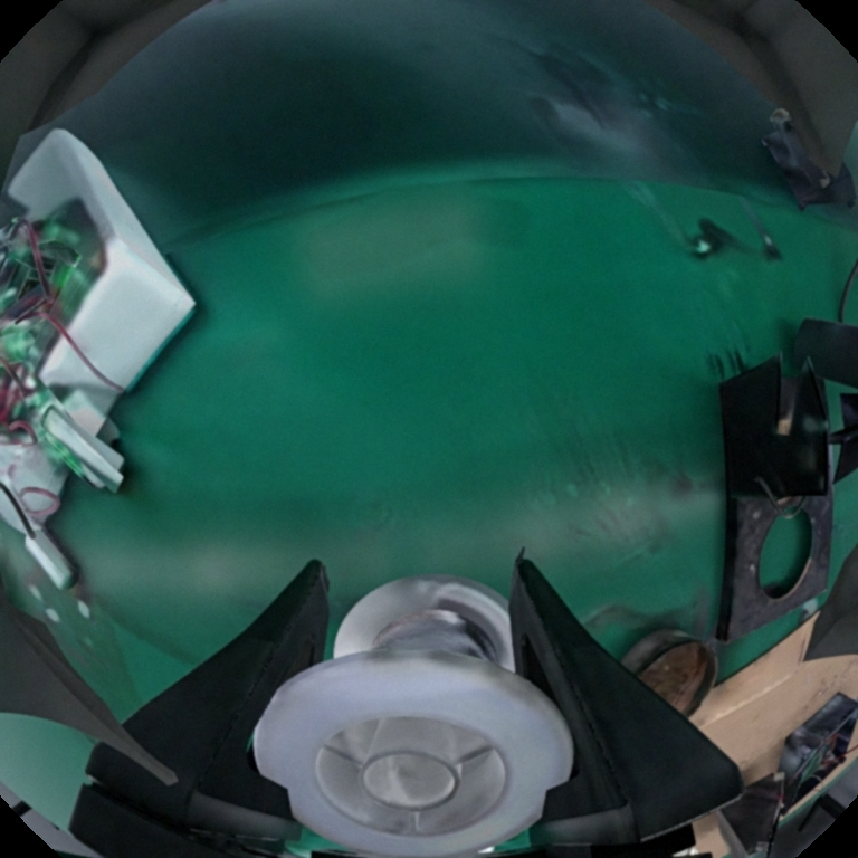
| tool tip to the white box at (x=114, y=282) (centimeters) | 20.3 |
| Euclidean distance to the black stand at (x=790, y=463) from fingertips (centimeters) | 17.3 |
